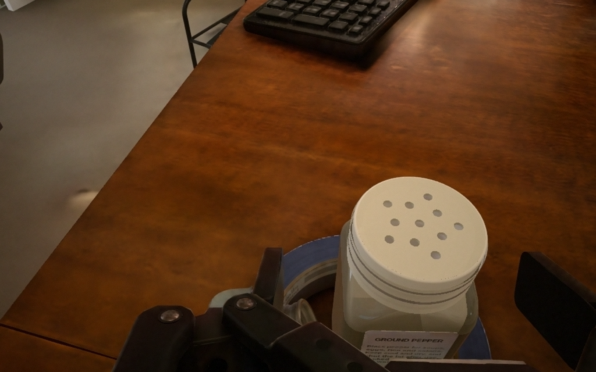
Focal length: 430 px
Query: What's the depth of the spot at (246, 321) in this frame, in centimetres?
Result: Approximately 10.4 centimetres.
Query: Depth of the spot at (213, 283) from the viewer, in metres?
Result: It's roughly 0.233 metres from the lens.
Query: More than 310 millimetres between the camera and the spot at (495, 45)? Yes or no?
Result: yes
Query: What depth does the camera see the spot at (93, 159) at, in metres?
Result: I'd estimate 1.427 metres.
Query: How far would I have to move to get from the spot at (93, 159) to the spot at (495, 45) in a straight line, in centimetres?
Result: Just about 135.0 centimetres.
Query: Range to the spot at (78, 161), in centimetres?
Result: Its depth is about 142.0 centimetres.
